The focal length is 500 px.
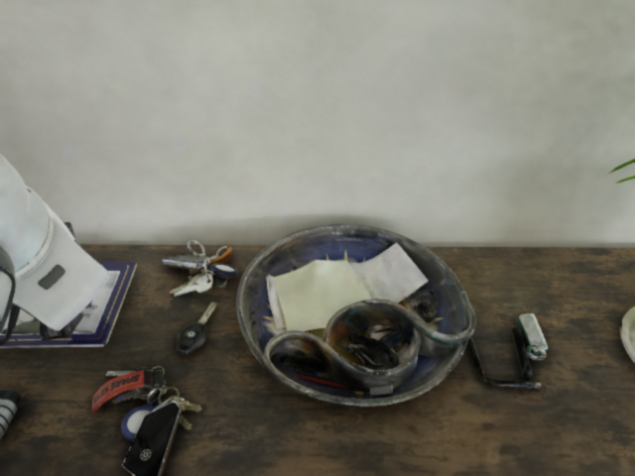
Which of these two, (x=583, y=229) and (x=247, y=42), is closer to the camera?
(x=247, y=42)

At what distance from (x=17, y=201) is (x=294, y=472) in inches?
13.20

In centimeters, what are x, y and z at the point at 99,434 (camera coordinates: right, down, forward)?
(-21.8, 19.7, 50.2)

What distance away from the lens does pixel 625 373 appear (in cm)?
57.1

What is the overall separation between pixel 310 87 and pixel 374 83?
0.256ft

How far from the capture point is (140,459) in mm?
468

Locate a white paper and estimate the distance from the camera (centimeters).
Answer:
(377,272), 66.5 centimeters

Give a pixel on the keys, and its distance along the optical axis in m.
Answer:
(145, 420), 0.494 m

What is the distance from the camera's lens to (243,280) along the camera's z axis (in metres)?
0.61

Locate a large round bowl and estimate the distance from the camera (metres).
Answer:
(453, 325), 0.592 metres

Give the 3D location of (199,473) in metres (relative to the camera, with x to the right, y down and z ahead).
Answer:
(-0.111, 0.223, 0.473)

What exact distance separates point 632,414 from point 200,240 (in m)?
0.58

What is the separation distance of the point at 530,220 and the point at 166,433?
56.7 centimetres

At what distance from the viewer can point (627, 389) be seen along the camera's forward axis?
0.56 m

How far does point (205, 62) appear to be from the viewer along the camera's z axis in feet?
1.92

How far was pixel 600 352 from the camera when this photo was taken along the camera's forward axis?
0.59 meters

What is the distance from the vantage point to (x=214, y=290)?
2.187ft

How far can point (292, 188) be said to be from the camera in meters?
0.70

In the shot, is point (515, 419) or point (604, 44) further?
point (604, 44)

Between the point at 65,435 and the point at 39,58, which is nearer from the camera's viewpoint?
the point at 65,435

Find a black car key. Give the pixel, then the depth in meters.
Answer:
(187, 343), 0.578 meters

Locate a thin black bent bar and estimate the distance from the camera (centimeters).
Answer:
[473, 349], 58.7 centimeters
